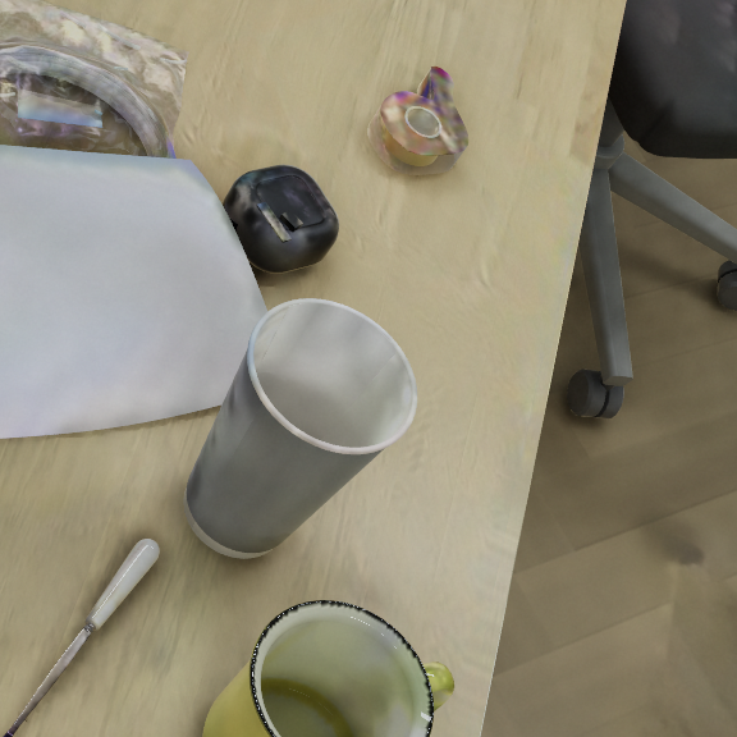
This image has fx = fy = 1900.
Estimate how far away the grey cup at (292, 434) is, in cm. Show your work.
Real span ≈ 8.0 cm
Edges: (236, 371), (340, 488)
Span in pixels = √((340 − 236)² + (488 − 371)²) = 157 px
Distance from the camera = focal length × real span / span in pixels = 1900 × 8.0 / 157 = 96.8 cm
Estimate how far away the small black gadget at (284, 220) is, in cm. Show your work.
Real span ≈ 6.5 cm
Edges: (261, 168), (305, 267)
Span in pixels = √((305 − 261)² + (267 − 168)²) = 108 px
Distance from the camera = focal length × real span / span in pixels = 1900 × 6.5 / 108 = 114.4 cm
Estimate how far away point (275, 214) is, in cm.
112.6
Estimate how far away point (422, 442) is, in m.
1.121
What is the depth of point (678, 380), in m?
2.277
